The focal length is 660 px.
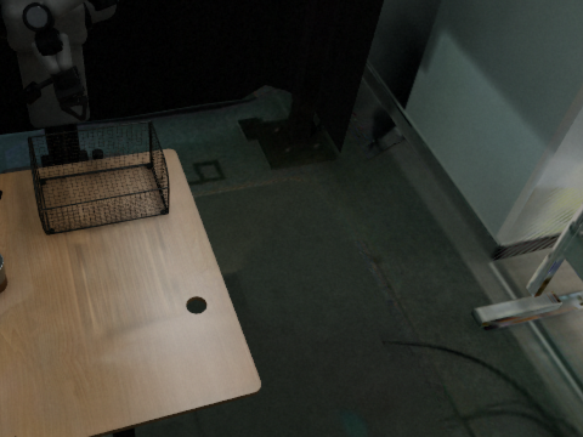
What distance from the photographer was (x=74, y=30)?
5.485 feet

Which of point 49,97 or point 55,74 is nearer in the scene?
point 55,74

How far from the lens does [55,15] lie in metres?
1.460

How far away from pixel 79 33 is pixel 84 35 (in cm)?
1.9

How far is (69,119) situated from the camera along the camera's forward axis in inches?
74.99

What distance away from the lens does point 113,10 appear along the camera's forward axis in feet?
5.674

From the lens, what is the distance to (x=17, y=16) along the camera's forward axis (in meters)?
1.589

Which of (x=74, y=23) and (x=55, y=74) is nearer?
(x=55, y=74)

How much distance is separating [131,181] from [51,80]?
14.38 inches

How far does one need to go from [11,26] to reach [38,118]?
32.2cm

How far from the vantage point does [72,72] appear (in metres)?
1.537

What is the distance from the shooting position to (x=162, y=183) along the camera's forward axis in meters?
1.764

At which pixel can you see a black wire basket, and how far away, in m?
(163,172), 1.718 m

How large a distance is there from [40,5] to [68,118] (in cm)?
50.3

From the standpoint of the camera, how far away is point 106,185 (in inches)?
69.96

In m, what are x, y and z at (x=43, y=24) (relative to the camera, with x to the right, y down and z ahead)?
(-0.557, -0.432, 1.446)

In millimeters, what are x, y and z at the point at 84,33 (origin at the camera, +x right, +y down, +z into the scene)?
(-544, -484, 1698)

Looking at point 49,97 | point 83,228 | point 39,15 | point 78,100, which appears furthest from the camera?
point 49,97
